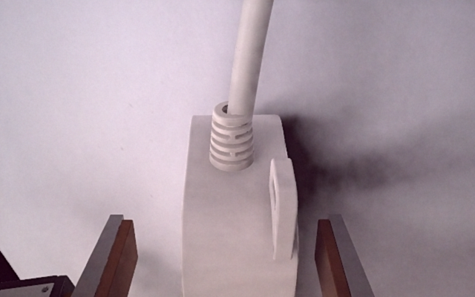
<question>remaining gripper advance to point 419,86? Reply in plain English.</question>
<answer>The along-axis distance from the fingertips to point 419,86 works out to 1.1 cm.</answer>
<question>From the fingertips, how far forward (along the gripper axis) is point 140,131? Reply in plain English.</question>
<answer>Only counting the approach direction, point 140,131 is forward of the fingertip plane by 10.4 cm.</answer>
<question>Give me the depth of point 149,57. Reply in plain English.</question>
<answer>The camera is separated from point 149,57 by 20.0 cm.</answer>
<question>In the image from the wrist camera, what shift lines the gripper up on point 419,86? Reply in plain English.</question>
<answer>To line the gripper up with point 419,86, it should move 5.3 cm to the right and 4.4 cm up.</answer>
<question>Move the end effector until it points at point 149,57 — how far in each direction, sideways and vertical? Reply in plain English.</question>
<answer>The lateral and vertical move bringing the gripper in line with point 149,57 is 3.5 cm to the left and 2.7 cm up.</answer>
<question>left or right of the jaws: point 140,131
Reply in plain English.</question>
<answer>In this image, point 140,131 sits on the gripper's left.</answer>
